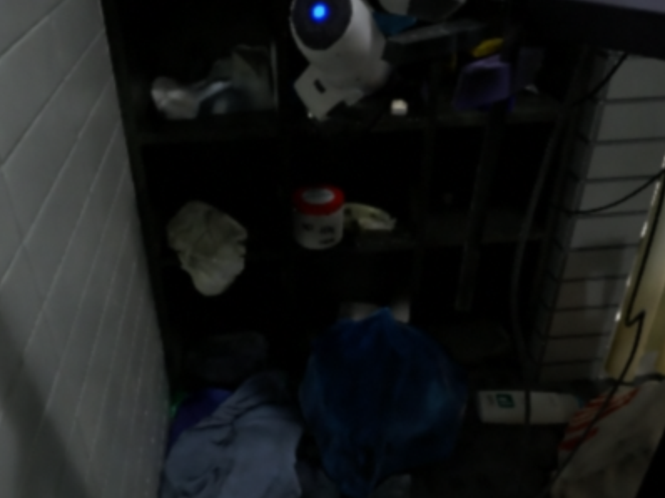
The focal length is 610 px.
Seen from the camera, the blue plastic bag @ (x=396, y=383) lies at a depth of 1.081 m.
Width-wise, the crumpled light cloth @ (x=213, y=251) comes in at 0.163 m.
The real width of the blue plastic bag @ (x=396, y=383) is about 0.318 m.
